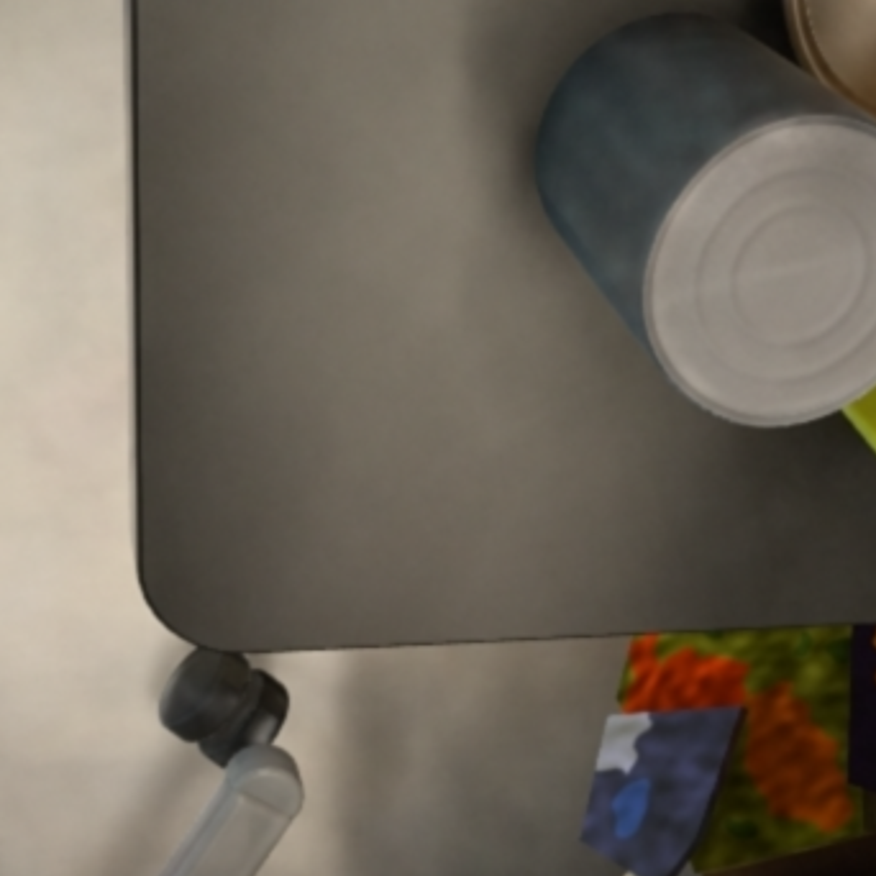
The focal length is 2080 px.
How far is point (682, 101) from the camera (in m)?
0.287
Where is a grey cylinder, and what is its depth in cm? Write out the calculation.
Pixel: (808, 219)
Opposite edges: (625, 324), (850, 99)
Apparent size = sqrt((850 - 625)**2 + (324 - 99)**2) = 318 px
True size ~ 4.1 cm
Distance = focal length * true size / apparent size = 2080 * 4.1 / 318 = 26.8 cm
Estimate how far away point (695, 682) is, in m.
0.980
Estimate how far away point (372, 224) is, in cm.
33.3
